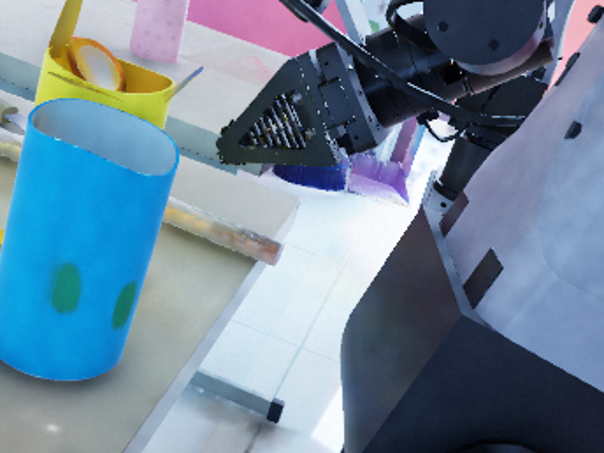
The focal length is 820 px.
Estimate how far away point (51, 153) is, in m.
0.338
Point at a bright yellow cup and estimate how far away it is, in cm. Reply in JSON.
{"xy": [148, 100], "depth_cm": 40.5}
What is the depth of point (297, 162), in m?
0.498
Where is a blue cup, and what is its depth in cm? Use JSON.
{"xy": [99, 183], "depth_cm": 33.9}
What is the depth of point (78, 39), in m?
0.431
